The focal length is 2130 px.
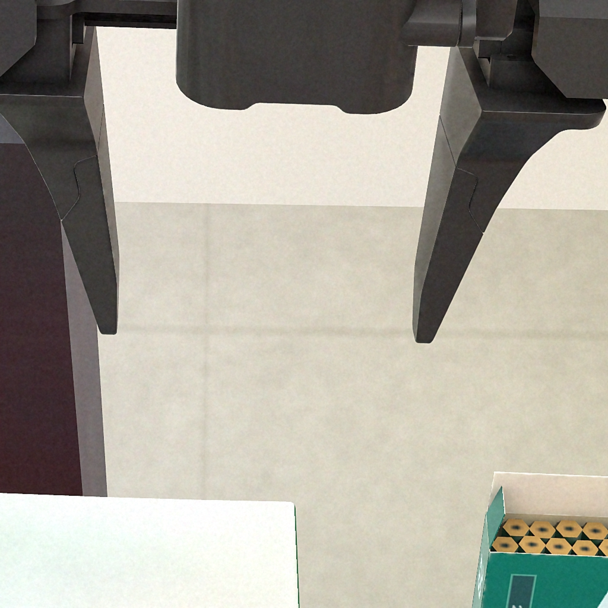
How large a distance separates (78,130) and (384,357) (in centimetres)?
194.5

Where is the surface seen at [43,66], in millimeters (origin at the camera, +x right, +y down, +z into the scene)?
(-58, -53, 471)

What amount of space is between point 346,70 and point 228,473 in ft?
6.312

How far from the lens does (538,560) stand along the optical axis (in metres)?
0.569

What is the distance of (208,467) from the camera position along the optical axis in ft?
7.629

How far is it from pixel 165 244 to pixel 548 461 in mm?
515

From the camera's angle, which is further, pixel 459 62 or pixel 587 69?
pixel 459 62

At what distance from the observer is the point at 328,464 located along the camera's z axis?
2.335 metres

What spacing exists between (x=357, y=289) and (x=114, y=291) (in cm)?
196.1

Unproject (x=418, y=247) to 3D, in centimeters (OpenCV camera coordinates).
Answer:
(2.8, -1.4, 52.6)

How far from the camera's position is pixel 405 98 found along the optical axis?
1.394ft

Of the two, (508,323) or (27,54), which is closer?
(27,54)

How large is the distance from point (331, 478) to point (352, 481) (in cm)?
2.3

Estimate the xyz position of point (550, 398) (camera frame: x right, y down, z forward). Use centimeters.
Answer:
(27.8, 10.6, 239.6)

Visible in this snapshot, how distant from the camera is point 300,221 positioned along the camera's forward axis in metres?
2.517

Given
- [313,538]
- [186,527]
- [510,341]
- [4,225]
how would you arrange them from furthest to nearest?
[510,341], [313,538], [4,225], [186,527]

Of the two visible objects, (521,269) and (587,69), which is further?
(521,269)

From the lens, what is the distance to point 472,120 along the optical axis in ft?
1.577

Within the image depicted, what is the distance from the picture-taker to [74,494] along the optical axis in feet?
3.634

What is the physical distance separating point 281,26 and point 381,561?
1.895 m

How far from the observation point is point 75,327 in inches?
40.39

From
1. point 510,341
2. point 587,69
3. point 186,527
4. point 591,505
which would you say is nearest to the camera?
point 587,69

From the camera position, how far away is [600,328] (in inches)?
96.55
